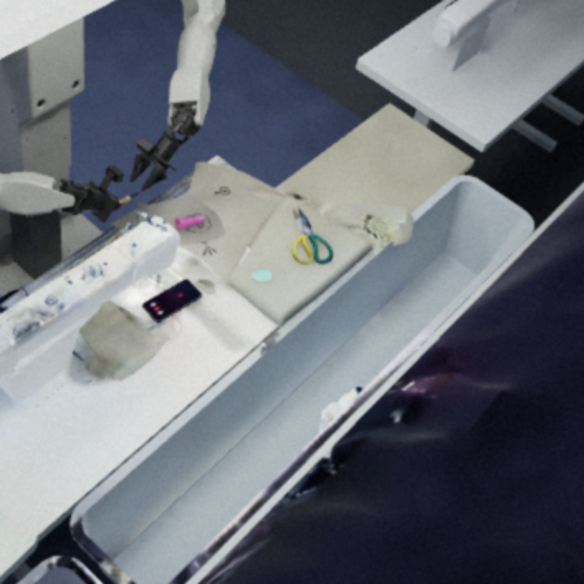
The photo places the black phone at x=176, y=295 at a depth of 2.60 m.
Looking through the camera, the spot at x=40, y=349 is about 2.27 m away.
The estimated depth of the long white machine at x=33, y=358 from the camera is 2.25 m.
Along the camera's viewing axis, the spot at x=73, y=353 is 2.44 m out.
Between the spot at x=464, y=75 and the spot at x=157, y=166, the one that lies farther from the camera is the spot at x=464, y=75.
